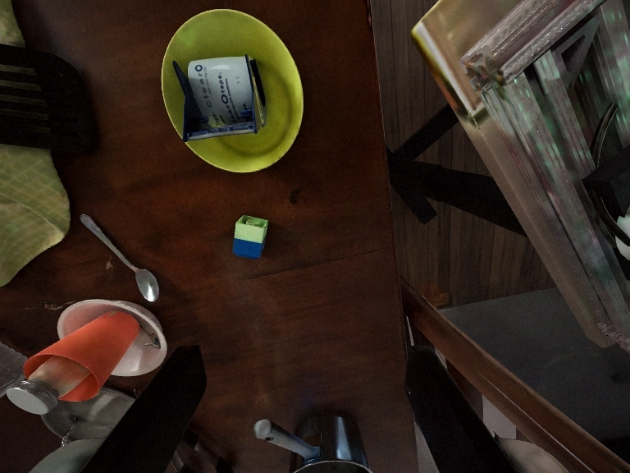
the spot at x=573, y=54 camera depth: 18.7 centimeters.
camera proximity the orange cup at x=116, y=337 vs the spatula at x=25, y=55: The spatula.
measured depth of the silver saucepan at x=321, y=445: 36.1 centimeters.
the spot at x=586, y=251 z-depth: 26.1 centimeters.
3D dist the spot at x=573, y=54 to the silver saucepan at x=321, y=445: 57.1 centimeters.
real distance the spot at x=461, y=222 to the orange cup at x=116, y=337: 130.8 centimeters.
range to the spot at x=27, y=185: 23.2 centimeters.
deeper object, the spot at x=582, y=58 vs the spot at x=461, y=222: The spot at x=461, y=222.
